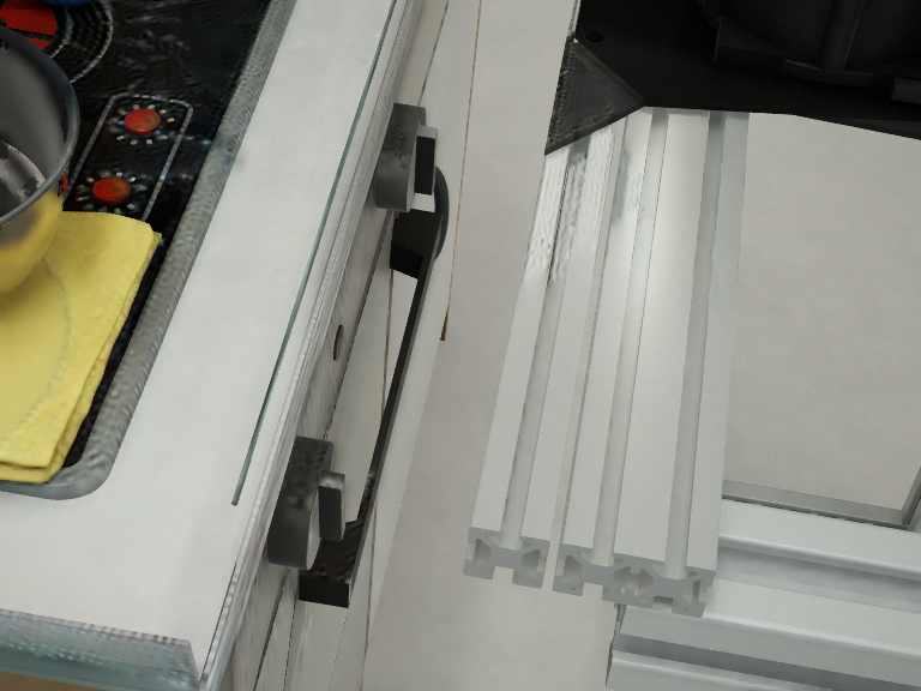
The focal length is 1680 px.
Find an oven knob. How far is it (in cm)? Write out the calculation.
Pixel: (404, 163)
Endpoints: (400, 210), (415, 105)
Size in pixels = √((415 − 400)² + (210 − 105)²) = 106 px
Actual size ≈ 4.1 cm
Depth = focal length × actual size / size in pixels = 1680 × 4.1 / 106 = 65.0 cm
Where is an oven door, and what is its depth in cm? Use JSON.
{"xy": [293, 654], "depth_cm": 64.6}
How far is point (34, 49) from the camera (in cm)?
51.4
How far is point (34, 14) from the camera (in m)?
0.61
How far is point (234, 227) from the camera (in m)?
0.55
